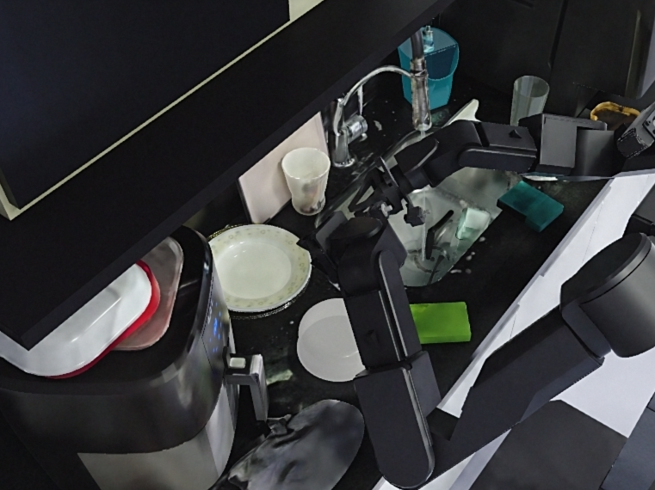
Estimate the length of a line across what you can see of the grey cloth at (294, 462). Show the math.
Real span ≈ 13.7 cm
Endpoints: (263, 440), (332, 489)
Span in the image = √((332 − 263)² + (489 − 440)²) = 85 px
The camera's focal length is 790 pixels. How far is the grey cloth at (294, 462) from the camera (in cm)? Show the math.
Depth = focal length × real span ÷ span in the image = 790 × 13.7 ÷ 85 = 127.3 cm
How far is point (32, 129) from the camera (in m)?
0.58
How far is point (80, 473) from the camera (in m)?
1.12
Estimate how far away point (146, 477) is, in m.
1.13
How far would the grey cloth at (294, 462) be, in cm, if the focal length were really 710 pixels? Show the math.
Depth = focal length × real span ÷ span in the image = 710 × 13.7 ÷ 85 = 114.4 cm
